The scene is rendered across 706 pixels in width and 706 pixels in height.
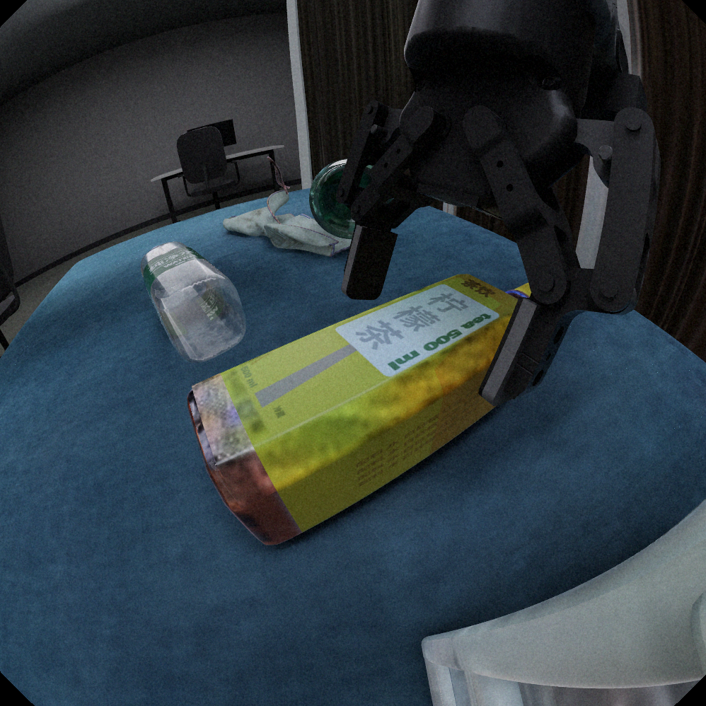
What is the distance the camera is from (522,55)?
6.2cm

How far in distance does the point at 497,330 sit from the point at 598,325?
0.17 metres

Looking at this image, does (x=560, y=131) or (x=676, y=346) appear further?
(x=676, y=346)

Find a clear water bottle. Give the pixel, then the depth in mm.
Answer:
(214, 305), 205 mm

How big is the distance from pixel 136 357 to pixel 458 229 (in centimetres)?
40.0

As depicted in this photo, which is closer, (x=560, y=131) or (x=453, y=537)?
(x=560, y=131)

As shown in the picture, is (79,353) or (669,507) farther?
(79,353)

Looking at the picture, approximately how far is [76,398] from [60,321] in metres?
0.22

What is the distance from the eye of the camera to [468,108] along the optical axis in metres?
0.09

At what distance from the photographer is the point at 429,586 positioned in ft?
0.34

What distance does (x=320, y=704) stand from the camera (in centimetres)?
6.9

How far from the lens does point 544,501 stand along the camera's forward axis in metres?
0.12

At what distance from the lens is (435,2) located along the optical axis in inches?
2.51

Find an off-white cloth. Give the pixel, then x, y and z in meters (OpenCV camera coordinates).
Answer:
(317, 240), at (-0.040, -0.126, 0.355)

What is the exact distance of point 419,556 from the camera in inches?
4.52

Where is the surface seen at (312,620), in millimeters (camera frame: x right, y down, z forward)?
(-16, 102, 96)

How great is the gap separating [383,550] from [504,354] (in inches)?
3.56

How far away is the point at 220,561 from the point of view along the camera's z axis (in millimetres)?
116

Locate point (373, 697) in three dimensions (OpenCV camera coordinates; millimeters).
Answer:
(7, 121, 70)
